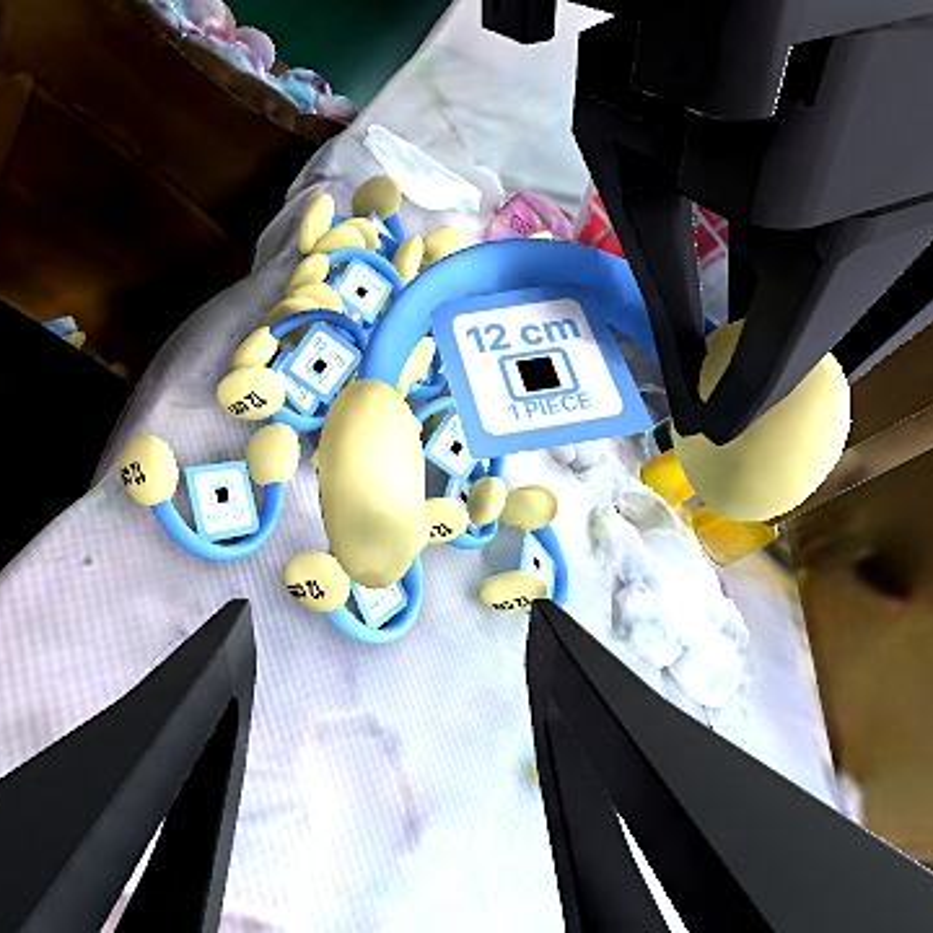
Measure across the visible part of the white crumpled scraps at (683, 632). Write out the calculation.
True size ≈ 22.5 cm
Edge pixels: (606, 504), (743, 732)
Size in the image = √((743 − 606)² + (732 − 504)²) = 266 px
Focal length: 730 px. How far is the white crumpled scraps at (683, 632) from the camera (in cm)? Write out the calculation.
Distance = focal length × true size ÷ size in the image = 730 × 22.5 ÷ 266 = 61.7 cm
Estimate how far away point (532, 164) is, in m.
1.029
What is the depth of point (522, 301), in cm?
18.2
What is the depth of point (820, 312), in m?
0.112
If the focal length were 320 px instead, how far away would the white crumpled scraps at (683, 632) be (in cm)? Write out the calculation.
Distance = focal length × true size ÷ size in the image = 320 × 22.5 ÷ 266 = 27.1 cm
